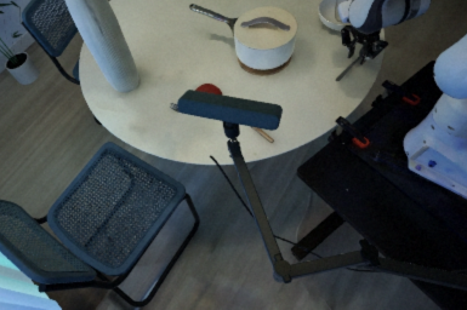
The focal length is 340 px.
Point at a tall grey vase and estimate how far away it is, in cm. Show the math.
Position in the image: (106, 26)
Edge pixels: (82, 36), (116, 19)
Size in the image = √((116 − 82)² + (36 − 19)²) = 38 px
Actual size ≈ 11.2 cm
Depth = focal length × actual size ÷ size in the image = 340 × 11.2 ÷ 38 = 100.2 cm
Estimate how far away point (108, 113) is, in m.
1.189
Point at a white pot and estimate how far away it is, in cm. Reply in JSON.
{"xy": [244, 52], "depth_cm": 110.5}
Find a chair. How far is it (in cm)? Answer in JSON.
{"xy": [80, 263], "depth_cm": 106.5}
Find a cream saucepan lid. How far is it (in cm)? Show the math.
Position in the image: (255, 29)
Edge pixels: (234, 27), (298, 27)
Size in the image = 298 − 234 = 64 px
Actual size ≈ 20.2 cm
Depth = focal length × actual size ÷ size in the image = 340 × 20.2 ÷ 64 = 107.3 cm
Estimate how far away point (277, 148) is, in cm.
100.3
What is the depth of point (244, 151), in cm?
101.6
